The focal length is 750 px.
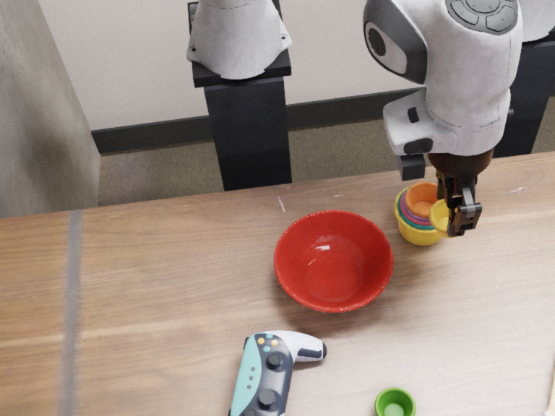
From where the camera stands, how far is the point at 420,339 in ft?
3.31

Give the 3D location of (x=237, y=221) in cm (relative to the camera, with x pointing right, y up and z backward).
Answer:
(-6.1, -2.0, -114.1)

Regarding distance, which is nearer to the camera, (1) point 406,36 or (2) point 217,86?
(1) point 406,36

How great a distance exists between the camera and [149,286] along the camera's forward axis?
1.08 m

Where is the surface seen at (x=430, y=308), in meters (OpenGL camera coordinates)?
(0.210, -0.138, -1.036)

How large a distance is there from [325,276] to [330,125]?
1.41 meters

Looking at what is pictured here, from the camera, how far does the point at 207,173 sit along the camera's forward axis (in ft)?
7.69

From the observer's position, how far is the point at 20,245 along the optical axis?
3.744 feet

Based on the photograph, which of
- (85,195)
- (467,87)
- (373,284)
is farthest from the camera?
(85,195)

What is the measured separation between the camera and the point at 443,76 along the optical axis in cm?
74.8

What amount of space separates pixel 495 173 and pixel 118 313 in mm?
604

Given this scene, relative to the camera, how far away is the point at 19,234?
3.785 feet

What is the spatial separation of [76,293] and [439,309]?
0.51 metres

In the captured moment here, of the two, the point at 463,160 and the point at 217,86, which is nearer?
the point at 463,160

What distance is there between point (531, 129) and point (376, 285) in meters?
0.66

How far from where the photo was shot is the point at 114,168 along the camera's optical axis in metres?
2.38

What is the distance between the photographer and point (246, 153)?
145.7 centimetres
